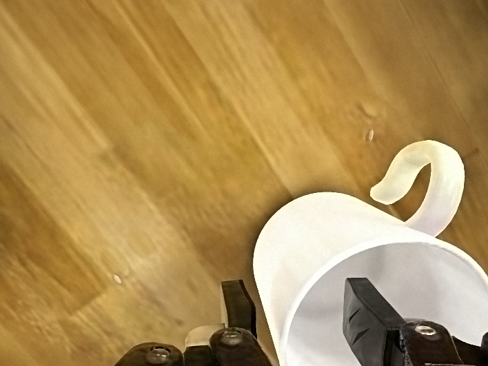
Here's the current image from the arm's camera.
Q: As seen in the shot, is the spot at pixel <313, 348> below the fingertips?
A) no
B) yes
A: B
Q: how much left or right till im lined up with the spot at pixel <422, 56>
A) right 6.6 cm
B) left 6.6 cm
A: A
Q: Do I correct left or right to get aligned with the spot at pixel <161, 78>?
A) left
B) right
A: A
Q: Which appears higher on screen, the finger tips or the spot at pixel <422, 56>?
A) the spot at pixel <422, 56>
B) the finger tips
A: A
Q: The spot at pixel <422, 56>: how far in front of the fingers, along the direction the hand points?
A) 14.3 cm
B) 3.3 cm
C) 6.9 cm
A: C
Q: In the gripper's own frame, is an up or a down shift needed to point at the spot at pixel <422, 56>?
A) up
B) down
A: A
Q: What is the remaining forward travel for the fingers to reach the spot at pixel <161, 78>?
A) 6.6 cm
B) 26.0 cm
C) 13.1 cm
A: A
